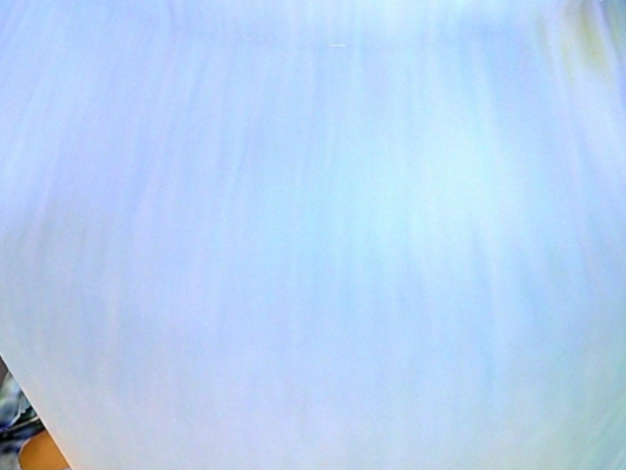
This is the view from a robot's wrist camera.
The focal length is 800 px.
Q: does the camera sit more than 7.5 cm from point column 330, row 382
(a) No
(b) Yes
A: (a) No
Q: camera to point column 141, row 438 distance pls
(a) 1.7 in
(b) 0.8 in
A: (a) 1.7 in
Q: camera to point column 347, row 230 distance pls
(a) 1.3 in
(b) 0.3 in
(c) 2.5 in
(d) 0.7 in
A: (a) 1.3 in
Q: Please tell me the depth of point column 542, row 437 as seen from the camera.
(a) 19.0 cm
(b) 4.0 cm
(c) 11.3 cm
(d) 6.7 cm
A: (b) 4.0 cm
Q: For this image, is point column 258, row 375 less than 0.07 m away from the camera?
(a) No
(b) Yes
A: (b) Yes
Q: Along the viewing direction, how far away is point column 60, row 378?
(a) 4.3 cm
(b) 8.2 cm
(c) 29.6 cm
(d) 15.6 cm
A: (a) 4.3 cm
